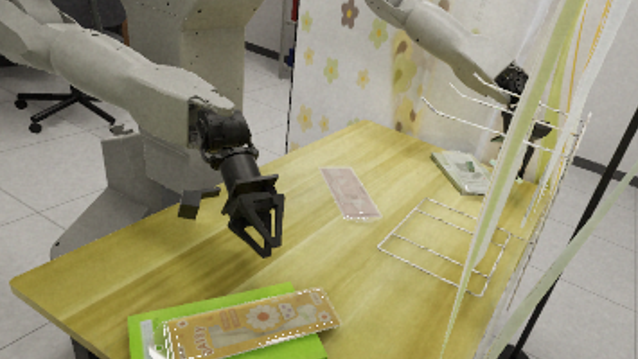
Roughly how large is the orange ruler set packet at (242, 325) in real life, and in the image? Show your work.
Actual size ≈ 24.0 cm
Opposite edges: (149, 352), (330, 301)
Apparent size = sqrt((330 - 149)^2 + (352 - 301)^2) = 188 px
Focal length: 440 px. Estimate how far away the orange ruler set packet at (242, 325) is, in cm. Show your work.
Distance = focal length * actual size / apparent size = 440 * 24.0 / 188 = 56.2 cm
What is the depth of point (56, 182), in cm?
204.8
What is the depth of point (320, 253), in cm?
78.5
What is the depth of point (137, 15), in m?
0.878
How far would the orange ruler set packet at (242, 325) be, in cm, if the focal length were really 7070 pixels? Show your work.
Distance = focal length * actual size / apparent size = 7070 * 24.0 / 188 = 902.6 cm
